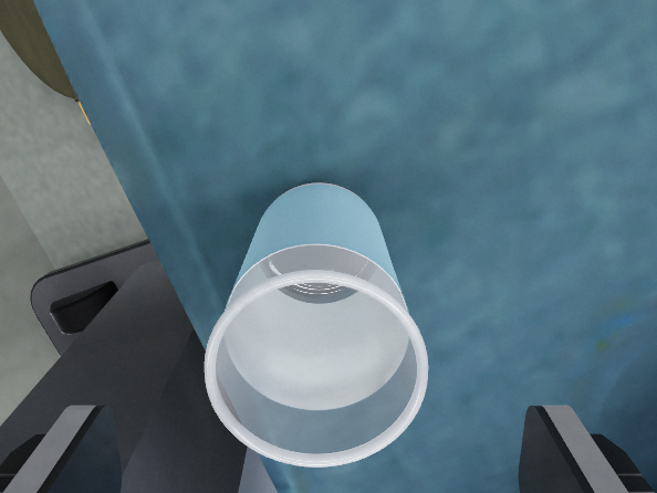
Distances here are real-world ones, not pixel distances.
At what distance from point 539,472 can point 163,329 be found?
473 mm

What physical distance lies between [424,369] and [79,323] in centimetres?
89.4

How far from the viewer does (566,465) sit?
9.1 centimetres

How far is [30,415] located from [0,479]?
0.41 metres

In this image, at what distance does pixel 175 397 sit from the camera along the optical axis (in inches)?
17.27

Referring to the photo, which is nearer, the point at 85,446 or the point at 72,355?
the point at 85,446

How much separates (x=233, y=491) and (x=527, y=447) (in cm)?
44.4

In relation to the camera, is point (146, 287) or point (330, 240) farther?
point (146, 287)

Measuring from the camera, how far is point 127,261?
94.4 cm

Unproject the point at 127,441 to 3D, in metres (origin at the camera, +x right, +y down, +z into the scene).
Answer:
(-0.129, 0.126, 0.371)

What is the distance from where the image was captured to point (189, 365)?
48.4 cm

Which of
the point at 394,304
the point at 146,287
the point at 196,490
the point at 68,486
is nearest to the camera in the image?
the point at 68,486

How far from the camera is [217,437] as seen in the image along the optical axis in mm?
498

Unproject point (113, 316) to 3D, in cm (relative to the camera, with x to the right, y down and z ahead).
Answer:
(-22.8, 7.5, 61.3)

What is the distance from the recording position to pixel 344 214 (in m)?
0.18

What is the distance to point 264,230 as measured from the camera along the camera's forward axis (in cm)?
18.5

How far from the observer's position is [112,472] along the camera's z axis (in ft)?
0.36
